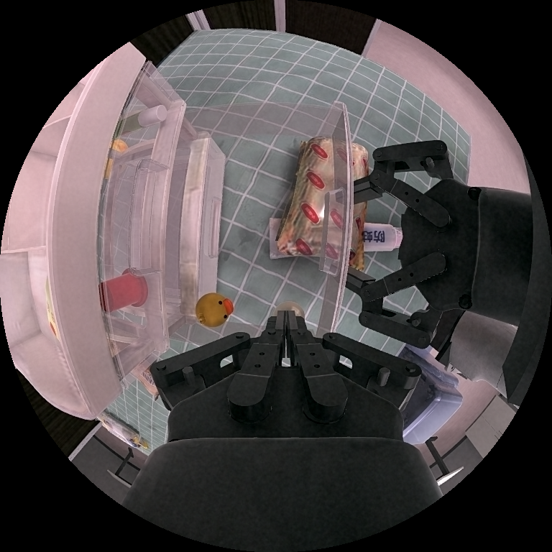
1. What distance is there between the point at (417, 272) and the yellow chick at pixel (215, 314)? I need it in centimeters.
15.3cm
2. Which is nearer in depth, the point at (454, 362) or the yellow chick at pixel (215, 314)?
The yellow chick at pixel (215, 314)
3. Estimate how far from the lens the point at (346, 95) is. I need it in centimeters.
19.2cm
4. What's the depth of the point at (417, 272) in this frame? I need it in centimeters.
9.2cm
